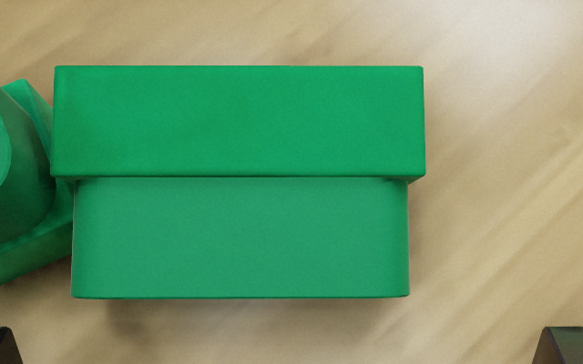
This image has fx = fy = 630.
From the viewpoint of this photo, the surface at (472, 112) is 5.6 in away.
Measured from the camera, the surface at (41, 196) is 4.3 in away.
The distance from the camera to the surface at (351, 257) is 4.1 in.
